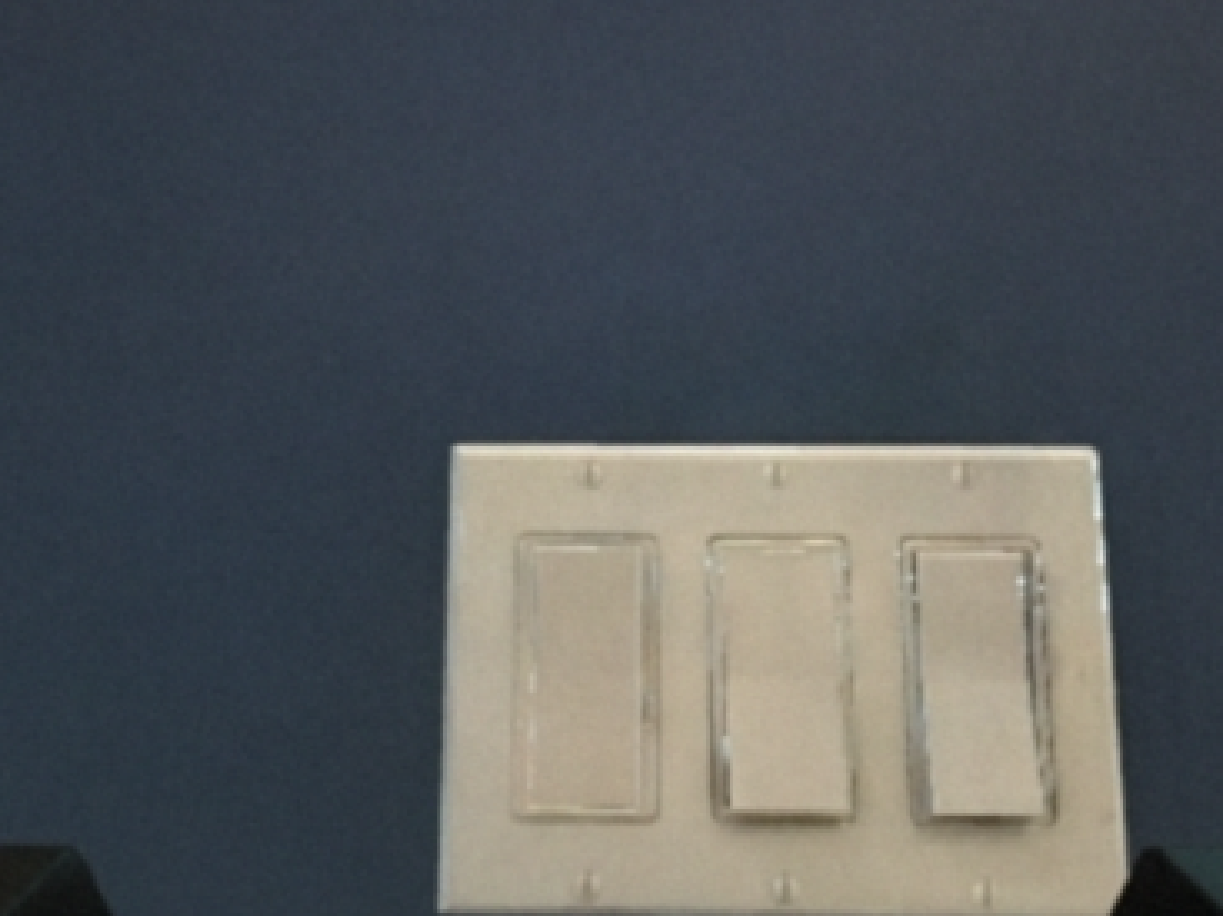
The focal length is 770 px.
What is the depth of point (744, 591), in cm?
18.5
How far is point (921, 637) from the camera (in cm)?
18.2
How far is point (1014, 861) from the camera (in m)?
0.177
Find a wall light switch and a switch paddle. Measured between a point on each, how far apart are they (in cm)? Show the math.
Wall light switch: at (971, 494), depth ~ 18.8 cm
Switch paddle: at (581, 697), depth ~ 18.3 cm
Offset across the image ~ 10.7 cm
Depth offset = 18.8 - 18.3 = 0.5 cm
Distance = sqrt(offset across the image**2 + depth offset**2) = sqrt(10.7**2 + 0.5**2) = 10.7 cm
